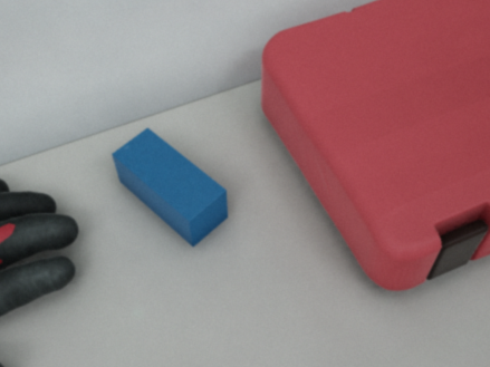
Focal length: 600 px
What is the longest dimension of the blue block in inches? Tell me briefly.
3.5 inches, roughly.
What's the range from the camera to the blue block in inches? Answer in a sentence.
That's 16.5 inches.
